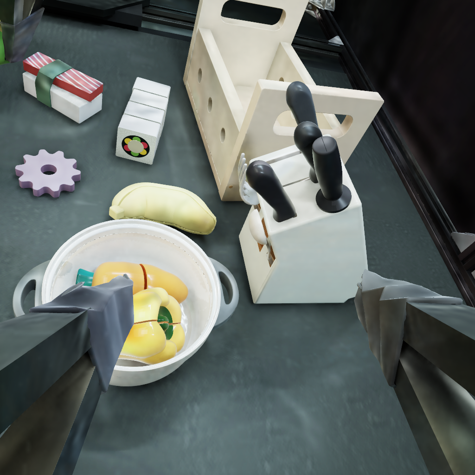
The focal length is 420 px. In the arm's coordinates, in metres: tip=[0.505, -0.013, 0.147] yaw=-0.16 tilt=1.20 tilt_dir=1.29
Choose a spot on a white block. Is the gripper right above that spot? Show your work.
White block: pixel (153, 100)
Going straight down, the gripper lands at: (152, 447)
Error right in the image ≈ -0.043 m
Error up in the image ≈ 0.321 m
Image right, in the arm's axes = (cos(yaw), sin(yaw)) = (cos(-0.16), sin(-0.16)) = (0.987, -0.159)
Image up, in the arm's axes = (-sin(yaw), cos(yaw)) = (0.159, 0.987)
Move = error right · image right + error up · image up = -0.043 · (0.987, -0.159) + 0.321 · (0.159, 0.987) = (0.009, 0.324) m
Goal = tip + move = (0.505, -0.013) + (0.009, 0.324) = (0.514, 0.311) m
Distance to move = √(0.009² + 0.324²) = 0.324 m
Lined up (within 0.02 m)? 0.324 ≥ 0.02, so no
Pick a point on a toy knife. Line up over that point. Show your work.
Toy knife: pixel (259, 176)
Going straight down, the gripper lands at: (152, 447)
Error right in the image ≈ 0.028 m
Error up in the image ≈ 0.113 m
Image right, in the arm's axes = (cos(yaw), sin(yaw)) = (cos(-0.16), sin(-0.16)) = (0.987, -0.159)
Image up, in the arm's axes = (-sin(yaw), cos(yaw)) = (0.159, 0.987)
Move = error right · image right + error up · image up = 0.028 · (0.987, -0.159) + 0.113 · (0.159, 0.987) = (0.046, 0.107) m
Goal = tip + move = (0.505, -0.013) + (0.046, 0.107) = (0.551, 0.094) m
Distance to move = √(0.046² + 0.107²) = 0.116 m
Lined up before moving (within 0.02 m)? 0.116 ≥ 0.02, so no
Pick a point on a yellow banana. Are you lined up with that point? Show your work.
Yellow banana: pixel (155, 198)
Going straight down, the gripper lands at: (152, 447)
Error right in the image ≈ -0.025 m
Error up in the image ≈ 0.190 m
Image right, in the arm's axes = (cos(yaw), sin(yaw)) = (cos(-0.16), sin(-0.16)) = (0.987, -0.159)
Image up, in the arm's axes = (-sin(yaw), cos(yaw)) = (0.159, 0.987)
Move = error right · image right + error up · image up = -0.025 · (0.987, -0.159) + 0.190 · (0.159, 0.987) = (0.006, 0.192) m
Goal = tip + move = (0.505, -0.013) + (0.006, 0.192) = (0.511, 0.179) m
Distance to move = √(0.006² + 0.192²) = 0.192 m
Lined up (within 0.02 m)? 0.192 ≥ 0.02, so no
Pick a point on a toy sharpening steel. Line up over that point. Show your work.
Toy sharpening steel: pixel (328, 202)
Going straight down, the gripper lands at: (152, 447)
Error right in the image ≈ 0.083 m
Error up in the image ≈ 0.123 m
Image right, in the arm's axes = (cos(yaw), sin(yaw)) = (cos(-0.16), sin(-0.16)) = (0.987, -0.159)
Image up, in the arm's axes = (-sin(yaw), cos(yaw)) = (0.159, 0.987)
Move = error right · image right + error up · image up = 0.083 · (0.987, -0.159) + 0.123 · (0.159, 0.987) = (0.101, 0.108) m
Goal = tip + move = (0.505, -0.013) + (0.101, 0.108) = (0.606, 0.095) m
Distance to move = √(0.101² + 0.108²) = 0.148 m
Lined up before moving (within 0.02 m)? 0.148 ≥ 0.02, so no
